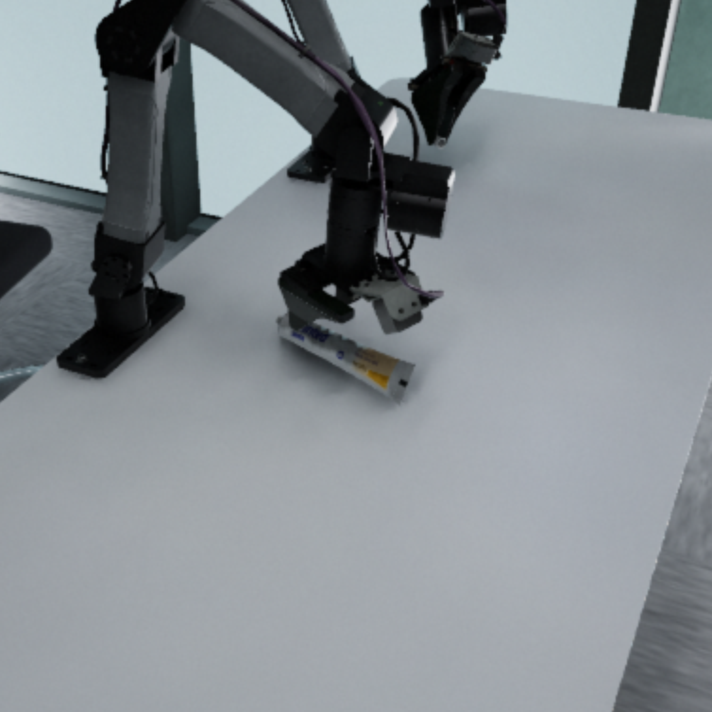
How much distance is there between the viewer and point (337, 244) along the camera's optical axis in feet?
3.804

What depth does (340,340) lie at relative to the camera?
1.256 m

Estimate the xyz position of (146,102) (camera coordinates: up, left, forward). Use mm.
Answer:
(266, 221, 1118)

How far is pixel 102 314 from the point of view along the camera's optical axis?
1274 millimetres

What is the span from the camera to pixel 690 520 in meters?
2.205

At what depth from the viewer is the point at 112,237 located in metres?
1.210

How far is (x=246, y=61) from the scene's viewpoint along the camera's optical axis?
3.515 feet

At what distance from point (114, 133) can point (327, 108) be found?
0.247 m

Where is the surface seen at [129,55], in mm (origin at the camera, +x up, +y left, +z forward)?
(302, 230, 1074)

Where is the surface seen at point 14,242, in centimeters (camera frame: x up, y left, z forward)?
(22.7, 68.3, 208.1)

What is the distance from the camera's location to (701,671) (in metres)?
1.867

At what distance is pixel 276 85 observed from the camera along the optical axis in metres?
1.078

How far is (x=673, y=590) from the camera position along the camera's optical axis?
2.033 meters
